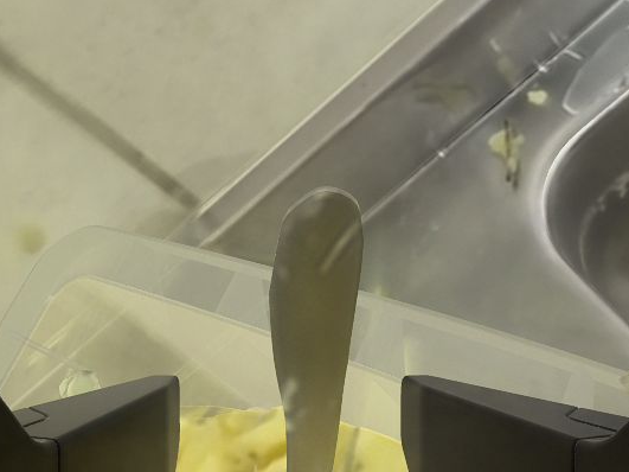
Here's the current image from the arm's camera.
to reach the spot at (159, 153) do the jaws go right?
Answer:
Nope.
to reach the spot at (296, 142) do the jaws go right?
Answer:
Yep.
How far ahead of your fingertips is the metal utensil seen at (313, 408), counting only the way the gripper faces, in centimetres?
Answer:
~4.8 cm.
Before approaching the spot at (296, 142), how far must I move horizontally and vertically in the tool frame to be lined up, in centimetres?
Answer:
1.5 cm to the right, 4.6 cm up.
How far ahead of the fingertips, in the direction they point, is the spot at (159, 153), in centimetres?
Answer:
~24.5 cm.
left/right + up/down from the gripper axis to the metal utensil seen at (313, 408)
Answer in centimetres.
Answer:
0.7 cm to the right, 1.6 cm down.
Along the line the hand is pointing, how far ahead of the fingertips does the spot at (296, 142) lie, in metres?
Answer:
~0.263 m.
